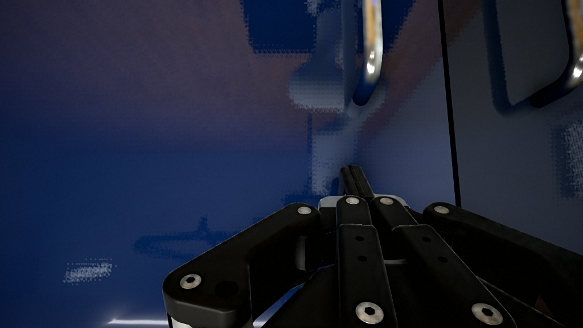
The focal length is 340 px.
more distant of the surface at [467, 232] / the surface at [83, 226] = surface at [83, 226]
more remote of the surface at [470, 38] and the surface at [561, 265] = surface at [470, 38]
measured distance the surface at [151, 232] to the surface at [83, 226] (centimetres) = 3.6
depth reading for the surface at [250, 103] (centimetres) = 19.1
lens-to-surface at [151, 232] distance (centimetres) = 17.6
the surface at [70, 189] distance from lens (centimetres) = 18.1
